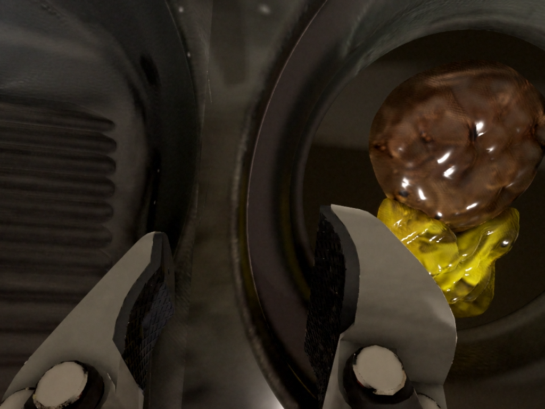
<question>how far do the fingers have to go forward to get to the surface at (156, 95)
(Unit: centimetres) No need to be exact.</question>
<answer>The surface at (156, 95): 16 cm.</answer>
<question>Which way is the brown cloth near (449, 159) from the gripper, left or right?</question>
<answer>Right, as far as I can tell.</answer>
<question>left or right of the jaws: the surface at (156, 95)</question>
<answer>From what I can see, left.</answer>
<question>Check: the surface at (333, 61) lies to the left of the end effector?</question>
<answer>Nope.</answer>
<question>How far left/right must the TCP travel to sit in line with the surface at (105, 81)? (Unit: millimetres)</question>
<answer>Maybe 126 mm left.</answer>
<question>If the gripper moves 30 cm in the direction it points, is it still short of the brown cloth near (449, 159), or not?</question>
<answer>Nope.</answer>
